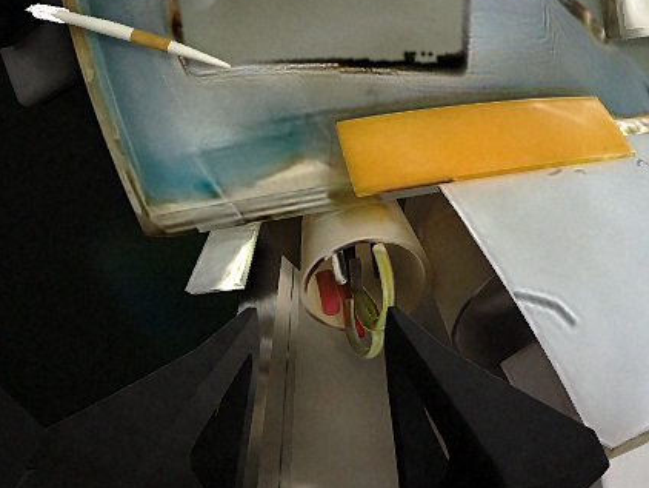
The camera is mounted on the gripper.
<question>Please identify which of the green handled scissors at [372, 320] and the spot at pixel [56, 451] is nearest the camera.</question>
<answer>The spot at pixel [56, 451].</answer>
<question>How far apart are the yellow block at [494, 151] and the green handled scissors at [372, 320] in real space, point to point? A rough figure will do.</question>
<answer>~12 centimetres.</answer>
<question>distance from camera to the spot at pixel [615, 357]? A rough figure will do.</question>
<answer>~8 centimetres.</answer>
<question>depth of the spot at pixel [552, 350]
A rough figure will do.</question>
<answer>~9 centimetres.</answer>
<question>How do the yellow block at [494, 151] and the spot at pixel [328, 288] compare, which is closer to the camera?</question>
<answer>The yellow block at [494, 151].</answer>
<question>Which is more close to camera, the spot at pixel [648, 163] or the spot at pixel [555, 327]?</question>
<answer>The spot at pixel [555, 327].</answer>
<question>Estimate the distance between the camera and the spot at pixel [182, 50]. A rough figure will do.</question>
<answer>~17 centimetres.</answer>
